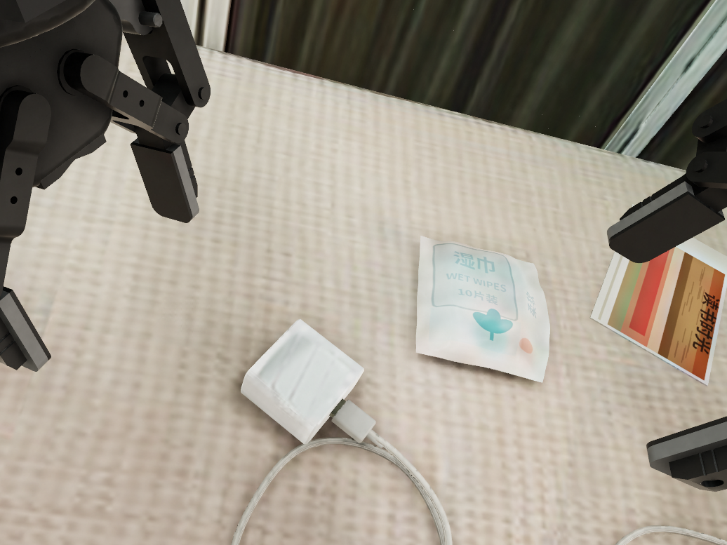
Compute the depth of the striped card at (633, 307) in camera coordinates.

~52.4 centimetres

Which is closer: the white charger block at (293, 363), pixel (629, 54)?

the white charger block at (293, 363)

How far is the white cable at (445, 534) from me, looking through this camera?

~37.7 centimetres

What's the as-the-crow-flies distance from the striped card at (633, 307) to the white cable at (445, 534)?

~24.4 centimetres

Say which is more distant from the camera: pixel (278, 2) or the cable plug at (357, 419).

pixel (278, 2)

